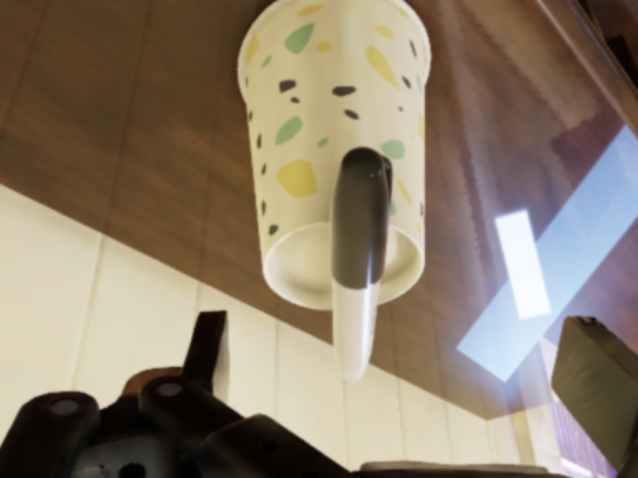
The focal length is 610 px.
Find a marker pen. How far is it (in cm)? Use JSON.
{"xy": [358, 335], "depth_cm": 23.2}
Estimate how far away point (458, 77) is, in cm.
28.1
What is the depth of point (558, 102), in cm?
29.2
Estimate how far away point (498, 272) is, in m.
0.41
